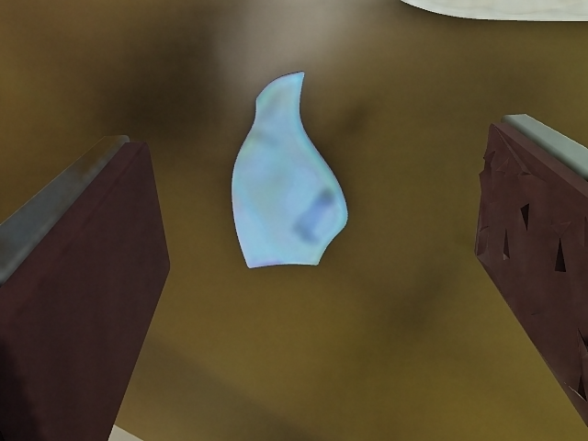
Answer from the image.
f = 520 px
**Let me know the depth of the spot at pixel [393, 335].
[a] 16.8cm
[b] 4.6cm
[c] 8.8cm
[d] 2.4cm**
[a] 16.8cm

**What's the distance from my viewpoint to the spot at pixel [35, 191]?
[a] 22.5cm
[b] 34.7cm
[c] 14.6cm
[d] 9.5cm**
[c] 14.6cm

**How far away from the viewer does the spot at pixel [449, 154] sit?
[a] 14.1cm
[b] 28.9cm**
[a] 14.1cm

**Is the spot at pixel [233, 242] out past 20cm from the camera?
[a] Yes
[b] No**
[b] No

